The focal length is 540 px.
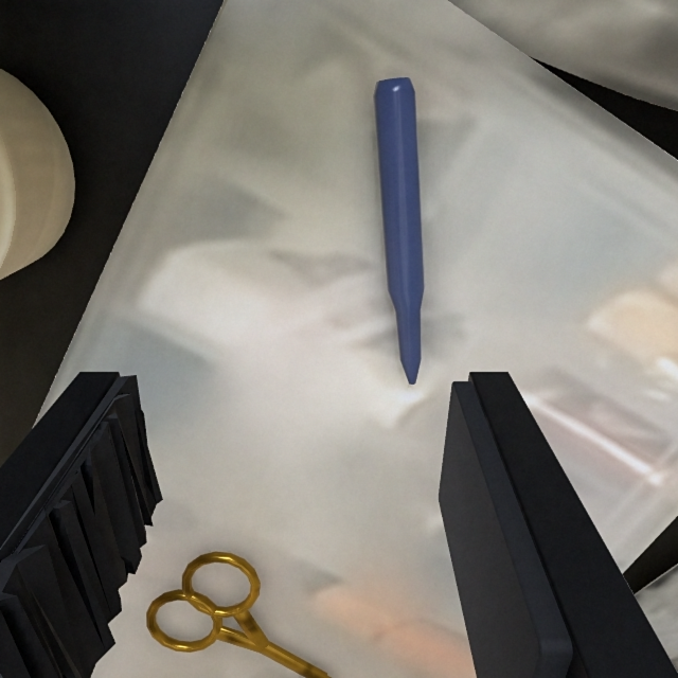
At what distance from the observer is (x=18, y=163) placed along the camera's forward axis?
14.3 cm

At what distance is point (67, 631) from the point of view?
0.220ft

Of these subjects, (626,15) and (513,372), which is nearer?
(626,15)

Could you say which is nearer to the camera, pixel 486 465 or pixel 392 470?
pixel 486 465

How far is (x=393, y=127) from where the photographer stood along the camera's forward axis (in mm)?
126

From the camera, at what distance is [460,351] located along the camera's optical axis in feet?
0.503

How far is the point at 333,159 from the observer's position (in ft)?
0.450

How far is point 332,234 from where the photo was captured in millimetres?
143

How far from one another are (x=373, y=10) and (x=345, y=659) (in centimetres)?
20.1

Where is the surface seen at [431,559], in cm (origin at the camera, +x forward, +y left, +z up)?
(17.7, -3.0, -7.2)

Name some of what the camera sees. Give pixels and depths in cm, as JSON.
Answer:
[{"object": "small gold scissors", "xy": [259, 642], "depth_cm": 18.5}]

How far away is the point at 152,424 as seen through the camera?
16.2 centimetres

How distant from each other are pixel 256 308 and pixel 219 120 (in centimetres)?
4.9

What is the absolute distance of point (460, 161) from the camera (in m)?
0.137

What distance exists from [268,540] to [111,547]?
0.332 feet

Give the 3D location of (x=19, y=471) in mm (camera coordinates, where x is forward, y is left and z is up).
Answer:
(69, 41, -17)

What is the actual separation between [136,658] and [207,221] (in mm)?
157
